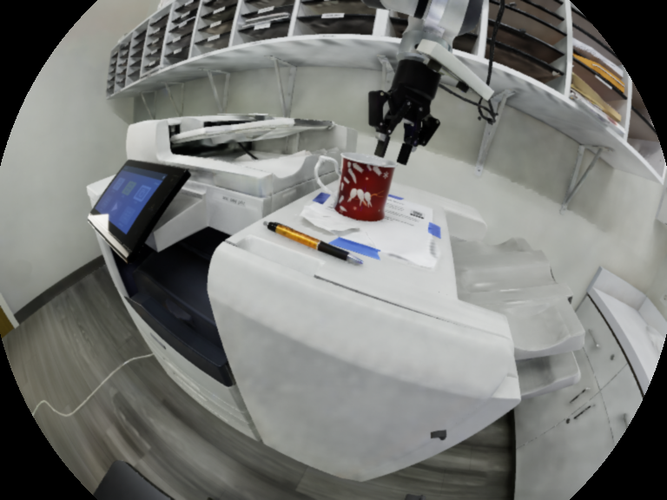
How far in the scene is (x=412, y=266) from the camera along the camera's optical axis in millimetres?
277

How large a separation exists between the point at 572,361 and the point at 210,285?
0.583 metres

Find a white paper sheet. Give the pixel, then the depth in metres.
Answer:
(417, 245), 0.327 metres

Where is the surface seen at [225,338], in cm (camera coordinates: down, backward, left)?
(12.5, -29.7, 15.4)

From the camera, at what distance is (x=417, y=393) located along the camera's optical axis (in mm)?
201

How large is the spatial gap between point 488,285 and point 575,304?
0.978m

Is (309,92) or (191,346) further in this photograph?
(309,92)

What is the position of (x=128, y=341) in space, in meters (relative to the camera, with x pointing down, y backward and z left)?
(0.552, -0.974, 1.232)

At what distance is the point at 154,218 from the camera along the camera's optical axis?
0.288 m

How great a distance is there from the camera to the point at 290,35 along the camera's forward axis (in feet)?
1.526

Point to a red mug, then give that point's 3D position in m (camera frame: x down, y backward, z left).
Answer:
(363, 172), at (-0.112, -0.328, -0.043)

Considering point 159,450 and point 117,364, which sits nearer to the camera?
point 159,450

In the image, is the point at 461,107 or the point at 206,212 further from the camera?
the point at 461,107

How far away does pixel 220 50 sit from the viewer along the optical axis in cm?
54.2

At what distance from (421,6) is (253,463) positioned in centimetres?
137.1

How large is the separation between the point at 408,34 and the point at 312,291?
15.72 inches

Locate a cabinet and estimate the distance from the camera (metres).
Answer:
(586,310), 0.615 metres

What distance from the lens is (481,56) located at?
0.341 meters

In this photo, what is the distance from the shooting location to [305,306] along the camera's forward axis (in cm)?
22.0

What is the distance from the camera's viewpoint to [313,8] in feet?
1.459
